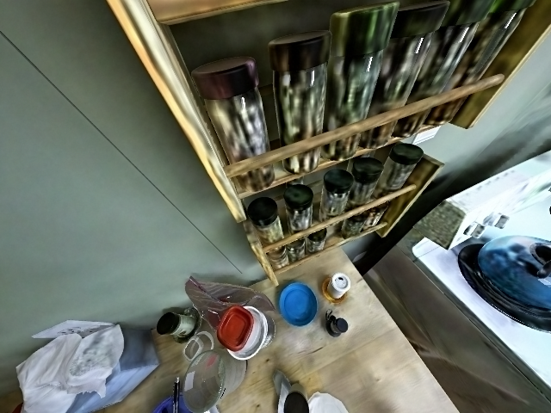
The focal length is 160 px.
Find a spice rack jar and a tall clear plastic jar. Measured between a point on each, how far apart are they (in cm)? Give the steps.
Spice rack jar: at (231, 86), depth ≈ 9.6 cm
Tall clear plastic jar: at (200, 378), depth ≈ 30.1 cm
Gap in the image plane ≈ 41.3 cm
Depth gap = 30.1 - 9.6 = 20.5 cm
Distance = √(gap in the image plane² + depth gap²) = √(41.3² + 20.5²) = 46.1 cm
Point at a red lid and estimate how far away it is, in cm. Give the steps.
Position in the image: (233, 323)
Opposite edges: (220, 320), (249, 335)
Apparent size = √((249 - 220)² + (335 - 320)²) = 33 px
Actual size ≈ 6.9 cm
Depth = focal length · actual size / apparent size = 160 · 6.9 / 33 = 33.5 cm
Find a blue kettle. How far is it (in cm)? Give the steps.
Position in the image: (509, 255)
Opposite edges: (514, 235), (514, 297)
Apparent size = 297 - 235 = 62 px
Actual size ≈ 17.3 cm
Depth = focal length · actual size / apparent size = 160 · 17.3 / 62 = 44.6 cm
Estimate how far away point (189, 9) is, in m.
0.077
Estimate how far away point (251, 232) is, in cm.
21.6
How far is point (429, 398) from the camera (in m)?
0.364
